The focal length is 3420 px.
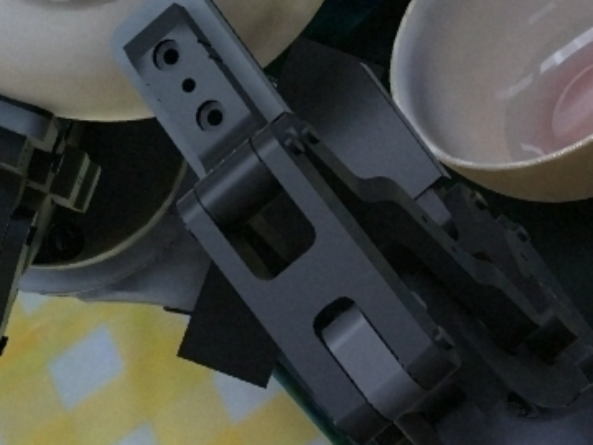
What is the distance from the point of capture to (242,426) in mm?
1202

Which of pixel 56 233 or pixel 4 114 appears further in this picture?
pixel 56 233

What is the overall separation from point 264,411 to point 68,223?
1.085 feet

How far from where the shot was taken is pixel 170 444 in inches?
47.86

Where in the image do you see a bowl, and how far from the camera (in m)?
[524,98], 1.201 m

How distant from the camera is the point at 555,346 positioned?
71.0 cm

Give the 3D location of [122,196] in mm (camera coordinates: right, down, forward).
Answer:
(-44, -7, 873)

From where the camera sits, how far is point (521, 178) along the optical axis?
112.5cm

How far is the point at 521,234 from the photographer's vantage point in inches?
30.51

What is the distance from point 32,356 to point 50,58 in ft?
1.830

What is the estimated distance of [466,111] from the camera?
119.2cm

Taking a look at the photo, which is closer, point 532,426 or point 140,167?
point 532,426

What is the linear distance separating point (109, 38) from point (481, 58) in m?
0.491

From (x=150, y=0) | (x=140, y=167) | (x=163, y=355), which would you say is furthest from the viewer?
(x=163, y=355)

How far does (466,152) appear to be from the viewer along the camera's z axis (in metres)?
1.177

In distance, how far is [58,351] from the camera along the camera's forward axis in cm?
127.1

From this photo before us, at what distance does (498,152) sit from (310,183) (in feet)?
1.786

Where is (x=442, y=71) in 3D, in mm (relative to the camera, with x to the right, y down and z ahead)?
(51, -53, 1191)
